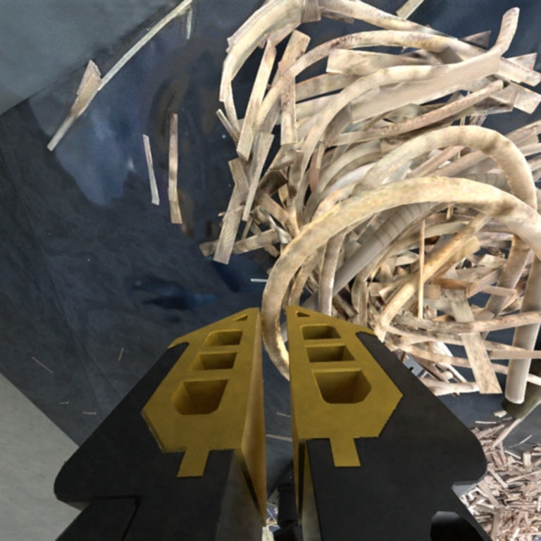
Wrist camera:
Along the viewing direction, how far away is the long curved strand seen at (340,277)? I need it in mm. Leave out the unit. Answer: 140
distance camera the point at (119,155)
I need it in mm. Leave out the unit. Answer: 270
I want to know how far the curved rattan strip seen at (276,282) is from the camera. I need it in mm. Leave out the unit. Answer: 84
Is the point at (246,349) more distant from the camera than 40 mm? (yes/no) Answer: yes
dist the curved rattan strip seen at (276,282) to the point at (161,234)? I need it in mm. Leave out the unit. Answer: 278
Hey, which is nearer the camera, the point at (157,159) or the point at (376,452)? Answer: point at (376,452)
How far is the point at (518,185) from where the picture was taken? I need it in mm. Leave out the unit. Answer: 108
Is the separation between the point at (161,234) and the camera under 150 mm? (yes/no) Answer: no
